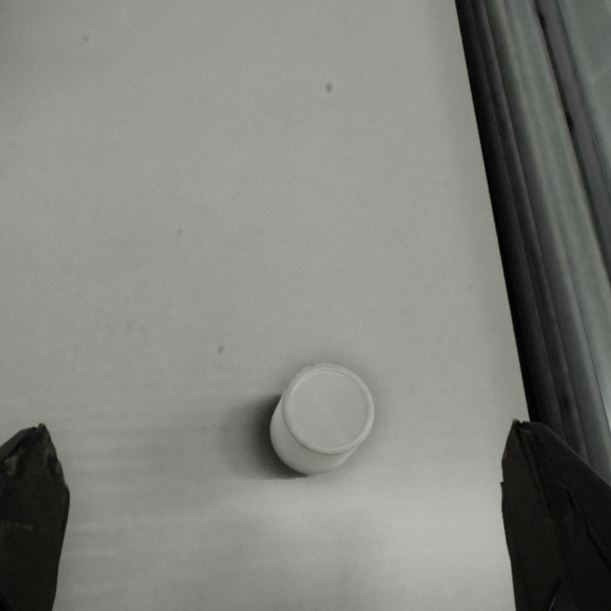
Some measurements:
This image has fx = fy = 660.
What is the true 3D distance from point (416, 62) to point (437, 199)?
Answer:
around 5.0 centimetres
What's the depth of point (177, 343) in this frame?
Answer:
around 15.7 centimetres
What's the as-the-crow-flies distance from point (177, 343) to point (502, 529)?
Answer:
around 8.6 centimetres
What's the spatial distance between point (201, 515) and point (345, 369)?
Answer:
around 4.4 centimetres
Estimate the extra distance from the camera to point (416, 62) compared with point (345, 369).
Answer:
around 6.7 centimetres
